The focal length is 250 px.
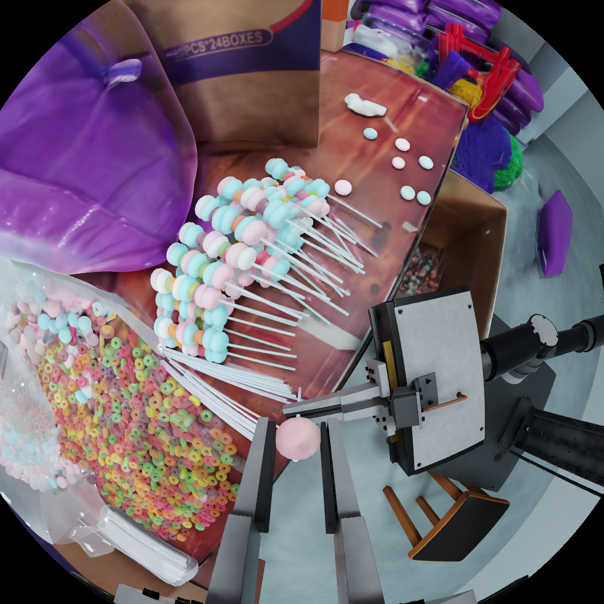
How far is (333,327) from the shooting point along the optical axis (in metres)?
0.306

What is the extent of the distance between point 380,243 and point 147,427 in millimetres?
434

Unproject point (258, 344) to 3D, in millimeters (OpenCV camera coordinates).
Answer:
(-55, 54, 303)

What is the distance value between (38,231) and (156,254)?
16.7 cm

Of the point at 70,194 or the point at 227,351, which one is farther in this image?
the point at 227,351

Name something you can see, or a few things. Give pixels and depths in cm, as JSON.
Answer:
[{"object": "candy skewer", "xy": [197, 264], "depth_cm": 24.0}, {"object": "stool", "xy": [468, 514], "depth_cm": 42.8}, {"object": "pink candy", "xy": [289, 437], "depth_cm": 8.7}]

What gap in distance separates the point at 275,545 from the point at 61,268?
1425mm

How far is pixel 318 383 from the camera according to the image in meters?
0.298

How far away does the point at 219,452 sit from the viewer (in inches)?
11.21

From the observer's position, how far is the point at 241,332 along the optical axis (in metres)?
0.305

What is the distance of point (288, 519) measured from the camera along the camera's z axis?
32.94 inches

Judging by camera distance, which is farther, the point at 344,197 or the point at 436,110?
the point at 436,110

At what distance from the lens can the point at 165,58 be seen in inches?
6.08

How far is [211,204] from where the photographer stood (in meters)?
0.234

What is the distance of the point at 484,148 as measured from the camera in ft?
2.795

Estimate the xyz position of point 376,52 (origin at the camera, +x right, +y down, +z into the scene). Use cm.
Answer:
(37.2, -124.3, 73.4)

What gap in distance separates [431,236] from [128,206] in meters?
1.018

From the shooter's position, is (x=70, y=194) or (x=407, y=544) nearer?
(x=70, y=194)
